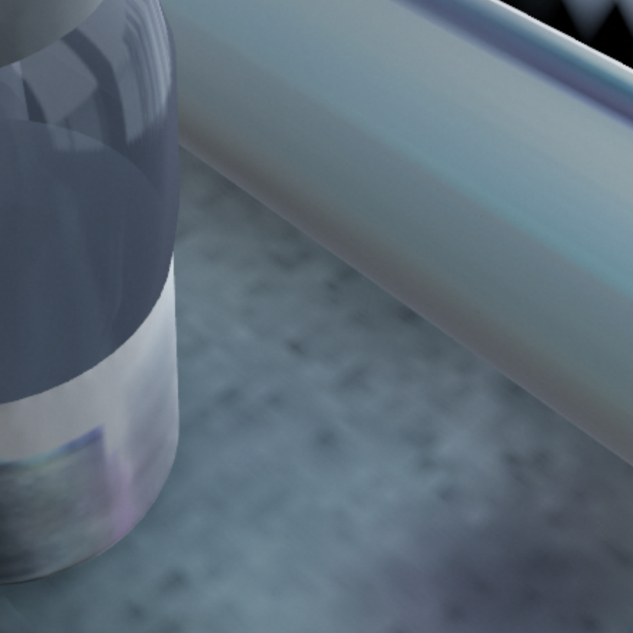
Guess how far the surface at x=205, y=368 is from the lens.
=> Approx. 272 mm.
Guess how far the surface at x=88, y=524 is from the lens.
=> Approx. 226 mm.
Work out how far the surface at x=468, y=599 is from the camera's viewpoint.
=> Approx. 240 mm.
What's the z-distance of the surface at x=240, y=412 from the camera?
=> Approx. 264 mm.
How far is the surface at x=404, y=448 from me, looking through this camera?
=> Approx. 261 mm.
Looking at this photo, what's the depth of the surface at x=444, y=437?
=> Approx. 264 mm.
